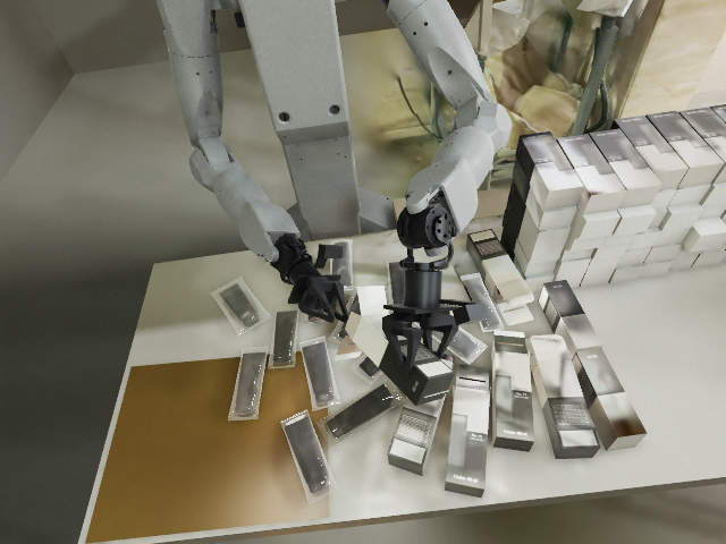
the clear plastic packet seen at (286, 315) distance to camera ... 1037 mm.
closest to lens, the stacked box seen at (543, 236) or pixel (211, 188) ... The stacked box seen at (543, 236).
farther item, the brown sheet seen at (172, 408) vs pixel (442, 203) ... The brown sheet seen at (172, 408).
lens-to-pixel (246, 479) distance ... 821 mm.
farther from camera (pixel (196, 71) vs pixel (475, 428)) ... Pixel (196, 71).
pixel (281, 382) camera distance ... 943 mm.
sensor-to-pixel (186, 49) distance ... 1014 mm.
true distance the stacked box seen at (543, 236) to pixel (211, 188) ... 803 mm.
